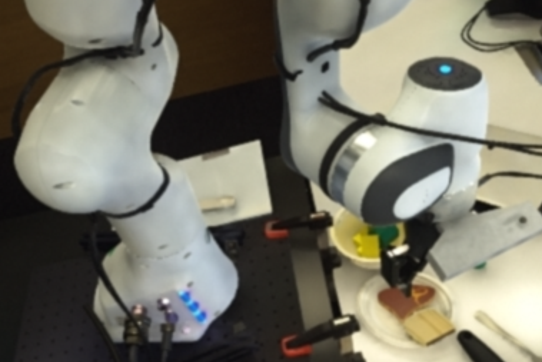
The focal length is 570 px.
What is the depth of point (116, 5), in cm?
44.9
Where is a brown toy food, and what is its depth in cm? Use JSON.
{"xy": [391, 304], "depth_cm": 94.9}
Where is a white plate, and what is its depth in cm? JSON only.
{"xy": [369, 315], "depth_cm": 95.3}
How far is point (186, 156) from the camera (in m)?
2.533
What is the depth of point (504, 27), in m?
1.351
